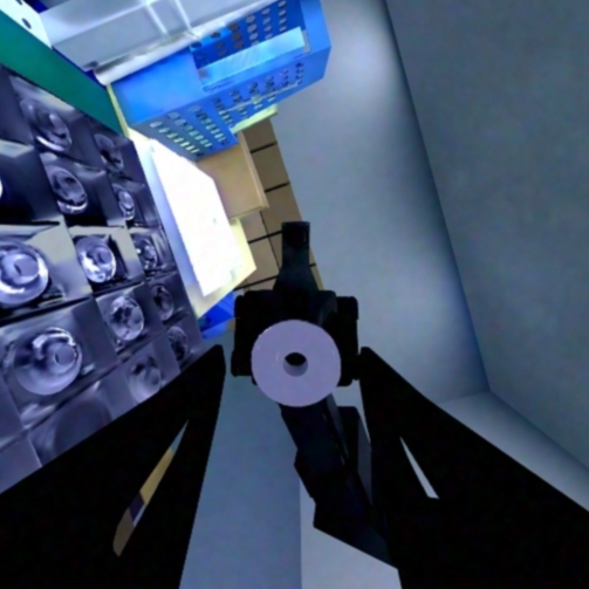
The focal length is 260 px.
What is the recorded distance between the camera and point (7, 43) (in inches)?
7.21

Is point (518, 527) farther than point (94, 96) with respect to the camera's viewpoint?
No

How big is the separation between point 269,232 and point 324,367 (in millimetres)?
1678

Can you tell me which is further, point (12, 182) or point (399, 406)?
point (12, 182)

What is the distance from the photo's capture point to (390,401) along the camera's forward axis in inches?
2.99

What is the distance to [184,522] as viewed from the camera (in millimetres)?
77

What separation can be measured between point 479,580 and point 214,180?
0.709m

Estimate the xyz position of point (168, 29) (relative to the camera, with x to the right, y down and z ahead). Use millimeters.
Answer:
(-152, -318, 254)

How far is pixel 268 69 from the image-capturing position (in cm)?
31.6

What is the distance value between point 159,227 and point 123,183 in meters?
0.060

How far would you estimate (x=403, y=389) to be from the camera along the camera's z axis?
74 mm

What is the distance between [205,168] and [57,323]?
568mm

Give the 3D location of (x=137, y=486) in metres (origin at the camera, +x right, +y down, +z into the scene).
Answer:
(-0.031, 0.036, 0.054)

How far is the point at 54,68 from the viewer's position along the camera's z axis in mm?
228

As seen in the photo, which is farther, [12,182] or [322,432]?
[322,432]

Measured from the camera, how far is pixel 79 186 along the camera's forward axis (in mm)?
186

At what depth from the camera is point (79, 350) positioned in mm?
167
